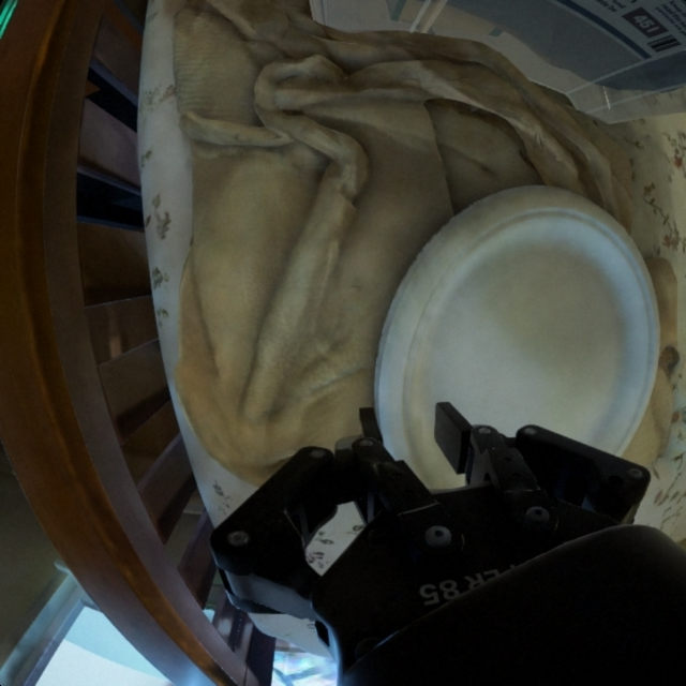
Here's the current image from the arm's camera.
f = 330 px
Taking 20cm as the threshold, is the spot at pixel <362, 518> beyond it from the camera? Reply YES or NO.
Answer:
NO.
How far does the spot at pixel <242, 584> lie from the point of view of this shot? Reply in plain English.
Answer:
6.6cm from the camera.
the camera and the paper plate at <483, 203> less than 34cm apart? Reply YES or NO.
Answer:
YES.
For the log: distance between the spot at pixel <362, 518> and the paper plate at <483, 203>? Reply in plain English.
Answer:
roughly 17.1cm
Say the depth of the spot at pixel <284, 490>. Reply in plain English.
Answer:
The spot at pixel <284, 490> sits about 9.0cm away.
